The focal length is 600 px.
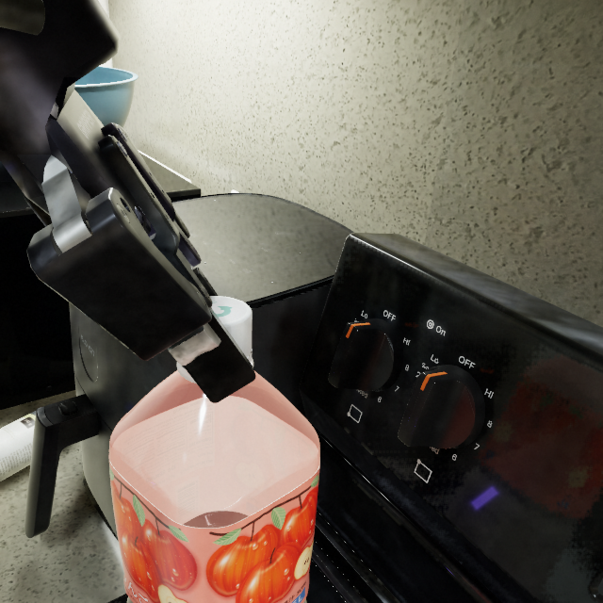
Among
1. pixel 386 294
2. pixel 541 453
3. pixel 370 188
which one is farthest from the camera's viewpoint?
pixel 370 188

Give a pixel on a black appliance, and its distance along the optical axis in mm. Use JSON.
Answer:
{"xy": [73, 423], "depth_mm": 541}

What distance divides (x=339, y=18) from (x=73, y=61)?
1.581 feet

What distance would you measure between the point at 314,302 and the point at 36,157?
0.344 metres

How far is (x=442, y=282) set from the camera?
403mm

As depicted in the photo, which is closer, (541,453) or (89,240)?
(89,240)

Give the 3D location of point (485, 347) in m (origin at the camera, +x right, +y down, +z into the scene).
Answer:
(0.115, 0.029, 0.373)

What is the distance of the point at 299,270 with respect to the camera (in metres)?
0.517

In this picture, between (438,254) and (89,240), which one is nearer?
(89,240)

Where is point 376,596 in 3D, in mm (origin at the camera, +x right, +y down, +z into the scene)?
(63, 247, 500)

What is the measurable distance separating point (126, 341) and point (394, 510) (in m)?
0.351

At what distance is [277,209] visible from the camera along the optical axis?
65.4 centimetres

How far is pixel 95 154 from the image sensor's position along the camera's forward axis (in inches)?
7.44

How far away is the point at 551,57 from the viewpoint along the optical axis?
0.420 meters

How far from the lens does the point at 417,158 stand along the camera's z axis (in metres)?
0.544

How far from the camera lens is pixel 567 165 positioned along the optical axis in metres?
0.427

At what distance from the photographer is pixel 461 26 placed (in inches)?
18.78

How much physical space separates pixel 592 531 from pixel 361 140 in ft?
1.356
